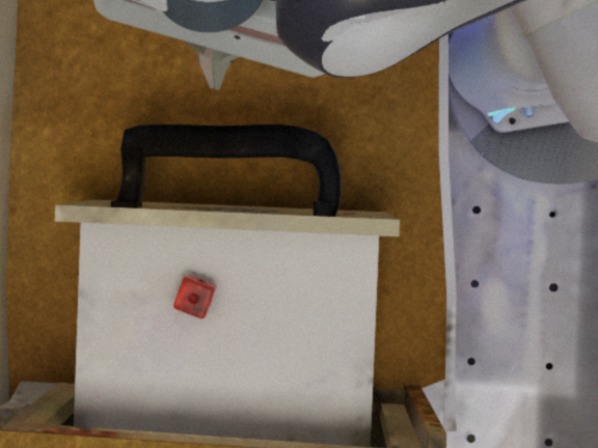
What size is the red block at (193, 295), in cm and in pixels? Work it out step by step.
Actual size ≈ 3.4 cm
Opposite edges: (178, 290), (211, 302)
Size in pixels = √((211 − 178)² + (302 − 290)²) = 35 px
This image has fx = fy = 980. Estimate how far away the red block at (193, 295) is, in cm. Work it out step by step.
Depth = focal length × actual size ÷ size in pixels = 980 × 3.4 ÷ 35 = 95.2 cm
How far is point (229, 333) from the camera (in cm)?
98.8
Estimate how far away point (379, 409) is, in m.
1.08
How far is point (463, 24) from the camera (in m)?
0.62
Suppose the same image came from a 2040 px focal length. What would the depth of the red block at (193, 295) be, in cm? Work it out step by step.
Depth = focal length × actual size ÷ size in pixels = 2040 × 3.4 ÷ 35 = 198.2 cm
